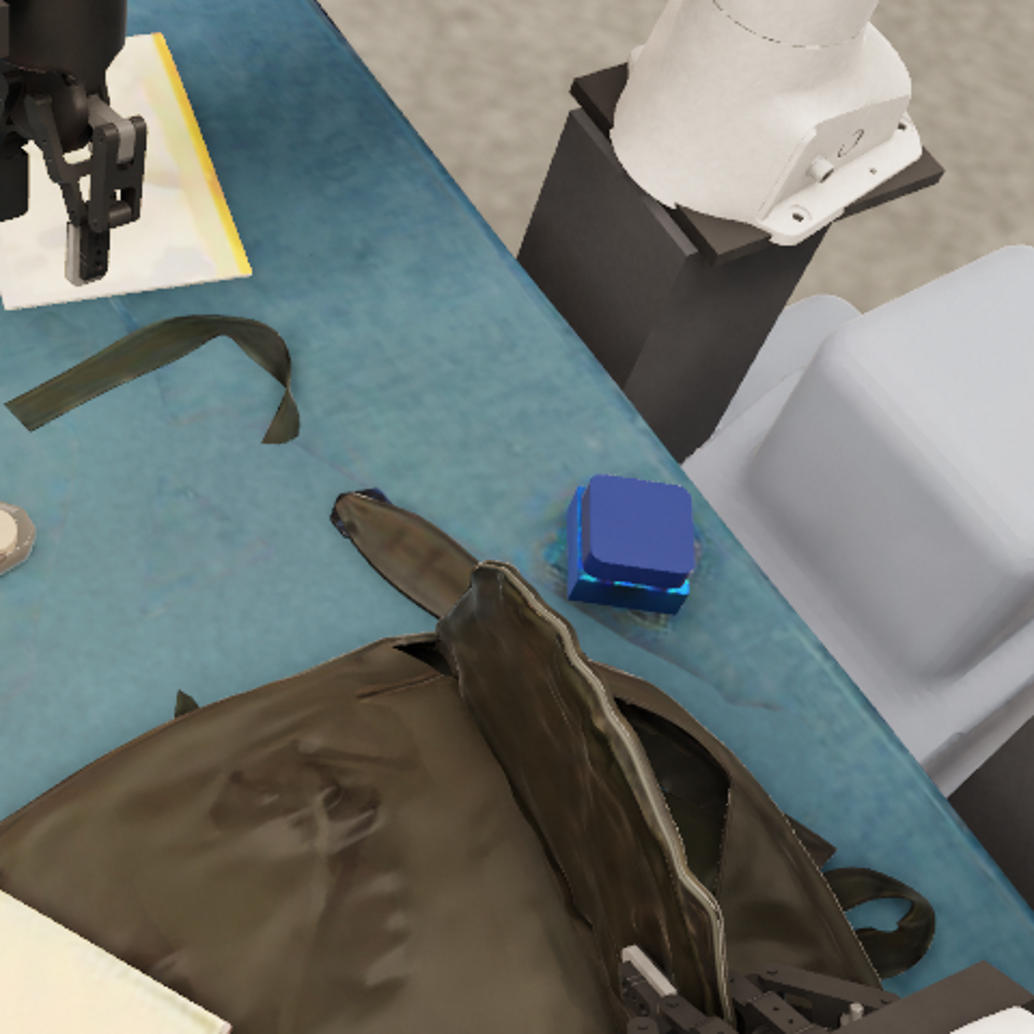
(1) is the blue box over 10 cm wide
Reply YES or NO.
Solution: NO
